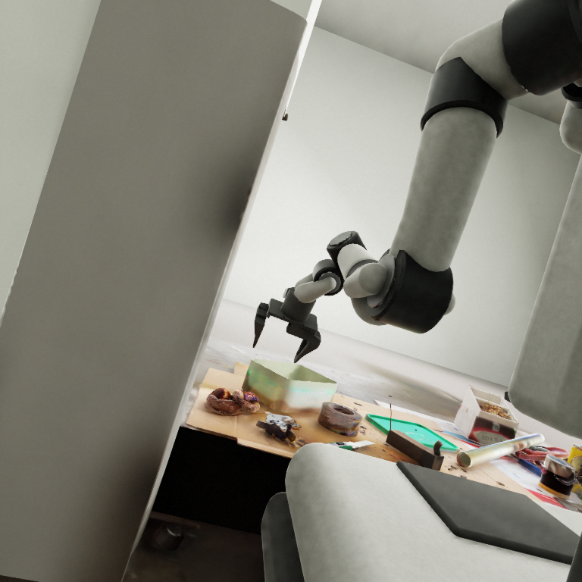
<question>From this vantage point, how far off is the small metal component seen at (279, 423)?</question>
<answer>63.7 centimeters</answer>
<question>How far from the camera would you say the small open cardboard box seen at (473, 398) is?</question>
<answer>113.8 centimeters</answer>
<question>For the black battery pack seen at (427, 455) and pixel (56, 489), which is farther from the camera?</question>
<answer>The black battery pack seen at (427, 455)</answer>
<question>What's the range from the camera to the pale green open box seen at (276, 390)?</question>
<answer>77.6 centimeters</answer>
